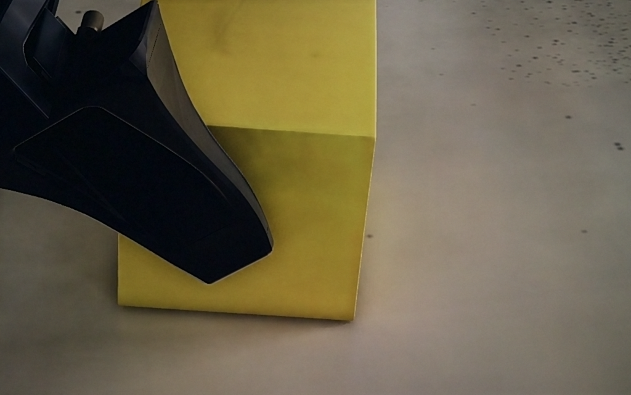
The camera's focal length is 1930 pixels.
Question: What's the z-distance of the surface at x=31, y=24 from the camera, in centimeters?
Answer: 39.4

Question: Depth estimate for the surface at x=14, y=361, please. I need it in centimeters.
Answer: 47.3

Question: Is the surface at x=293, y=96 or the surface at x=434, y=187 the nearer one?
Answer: surface at x=293, y=96

